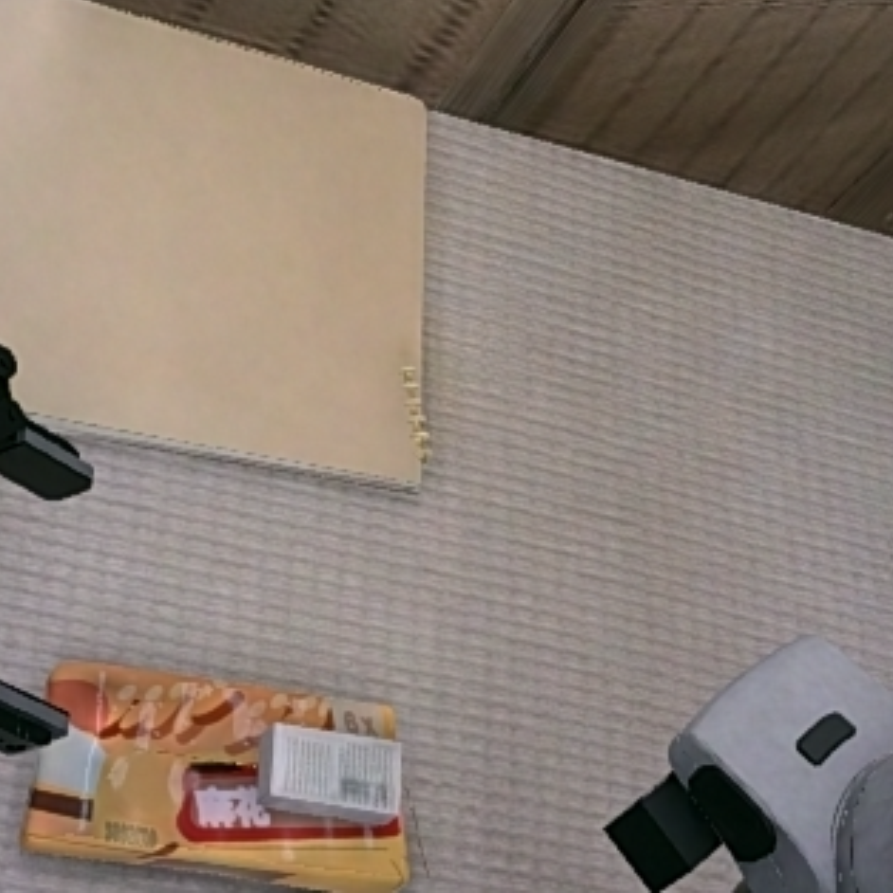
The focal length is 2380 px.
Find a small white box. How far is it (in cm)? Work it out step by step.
Position in the image: (339, 774)
Opposite edges: (259, 764), (400, 784)
Span in the image = sqrt((400 - 259)**2 + (784 - 764)**2) = 142 px
True span ~ 5.7 cm
Depth = focal length * true span / span in the image = 2380 * 5.7 / 142 = 95.5 cm
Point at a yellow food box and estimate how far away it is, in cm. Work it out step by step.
Position in the image: (146, 757)
Opposite edges: (211, 872), (236, 683)
Span in the image = sqrt((236 - 211)**2 + (872 - 683)**2) = 191 px
True span ~ 7.5 cm
Depth = focal length * true span / span in the image = 2380 * 7.5 / 191 = 93.5 cm
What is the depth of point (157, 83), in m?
1.102
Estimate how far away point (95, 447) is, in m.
1.003
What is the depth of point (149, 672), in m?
0.937
